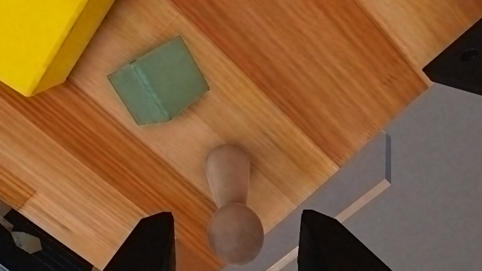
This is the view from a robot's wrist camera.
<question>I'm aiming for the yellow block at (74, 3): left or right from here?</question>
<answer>Left, no doubt.</answer>
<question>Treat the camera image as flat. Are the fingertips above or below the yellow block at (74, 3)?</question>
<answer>In the camera image, the fingertips are below the yellow block at (74, 3).</answer>
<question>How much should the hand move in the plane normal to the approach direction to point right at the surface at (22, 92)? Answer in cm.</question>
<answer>It's 8.2 cm to the left and 4.8 cm up.</answer>
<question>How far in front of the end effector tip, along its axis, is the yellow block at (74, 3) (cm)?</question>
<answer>Approximately 2.2 cm.</answer>
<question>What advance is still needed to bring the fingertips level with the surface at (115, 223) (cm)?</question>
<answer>Around 5.1 cm forward.</answer>
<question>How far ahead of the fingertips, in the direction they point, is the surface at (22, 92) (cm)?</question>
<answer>Estimated 2.2 cm.</answer>
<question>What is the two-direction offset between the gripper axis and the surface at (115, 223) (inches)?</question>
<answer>The alignment correction needed for the surface at (115, 223) in the tool frame is 2.5 in to the left and 1.4 in down.</answer>
